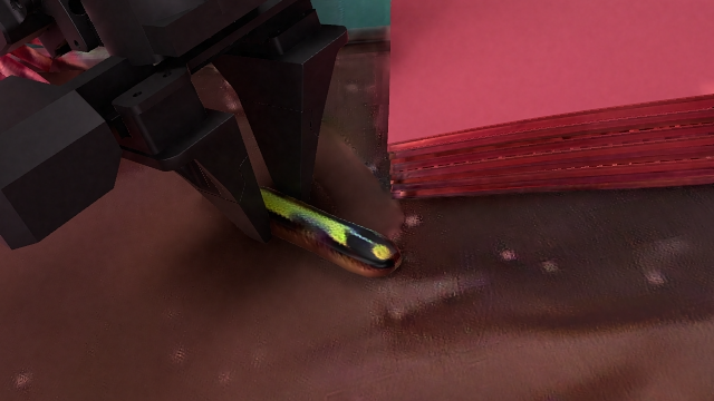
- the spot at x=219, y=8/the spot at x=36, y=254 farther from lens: the spot at x=36, y=254
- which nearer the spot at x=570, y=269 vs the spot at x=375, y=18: the spot at x=570, y=269
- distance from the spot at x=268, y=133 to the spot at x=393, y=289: 8.2 cm
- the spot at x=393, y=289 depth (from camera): 25.4 cm
